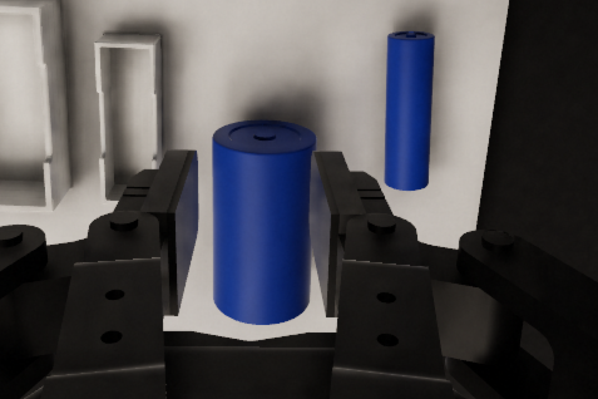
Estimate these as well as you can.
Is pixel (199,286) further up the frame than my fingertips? no
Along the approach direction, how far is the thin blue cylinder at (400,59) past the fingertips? 0.058 meters
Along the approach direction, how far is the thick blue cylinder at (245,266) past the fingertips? 0.040 meters
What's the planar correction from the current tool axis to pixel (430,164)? right 0.060 meters; down 0.019 meters
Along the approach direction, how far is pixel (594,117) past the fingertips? 0.076 meters
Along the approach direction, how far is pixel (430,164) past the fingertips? 0.071 meters
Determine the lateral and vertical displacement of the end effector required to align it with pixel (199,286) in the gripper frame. left 0.021 meters; down 0.068 meters
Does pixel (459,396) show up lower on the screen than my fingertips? yes
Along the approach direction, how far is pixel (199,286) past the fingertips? 0.072 meters
